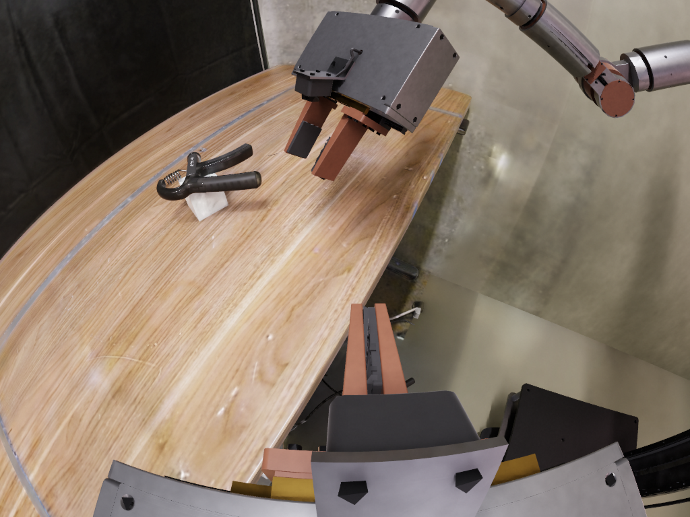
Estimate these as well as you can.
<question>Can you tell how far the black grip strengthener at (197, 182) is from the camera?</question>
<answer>Maybe 36 centimetres.</answer>
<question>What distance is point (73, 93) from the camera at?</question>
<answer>That's 42 centimetres.</answer>
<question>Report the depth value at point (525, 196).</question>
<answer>The camera is 93 centimetres from point (525, 196).</answer>
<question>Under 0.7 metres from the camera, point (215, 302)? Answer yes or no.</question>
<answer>Yes</answer>
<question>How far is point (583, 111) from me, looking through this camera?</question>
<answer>63 centimetres from the camera.</answer>
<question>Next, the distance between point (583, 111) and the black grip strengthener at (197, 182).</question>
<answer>100 centimetres</answer>
